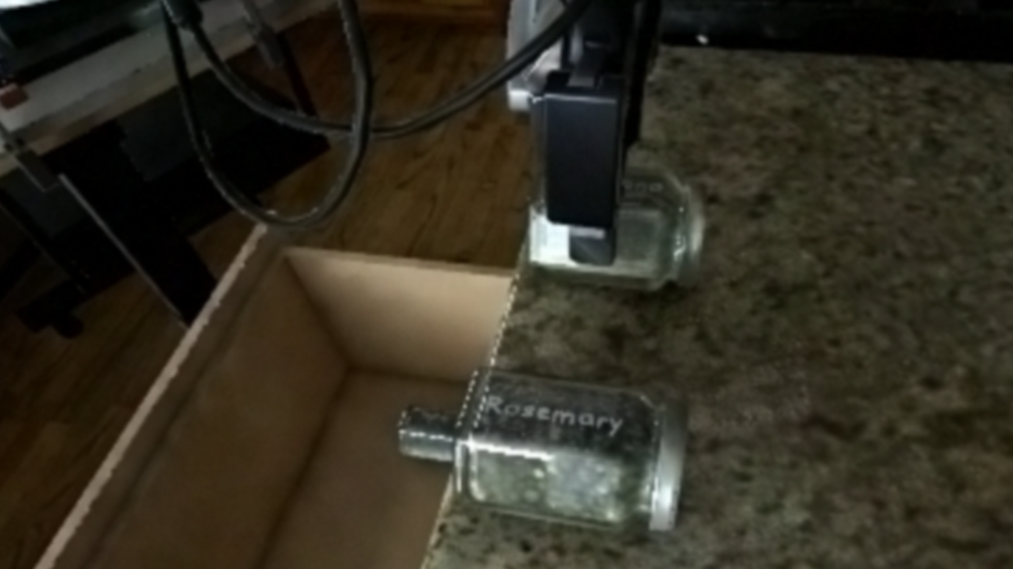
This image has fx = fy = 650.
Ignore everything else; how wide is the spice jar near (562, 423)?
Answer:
Roughly 7.9 centimeters.
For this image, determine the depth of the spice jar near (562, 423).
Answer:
It's 25.1 centimeters away.
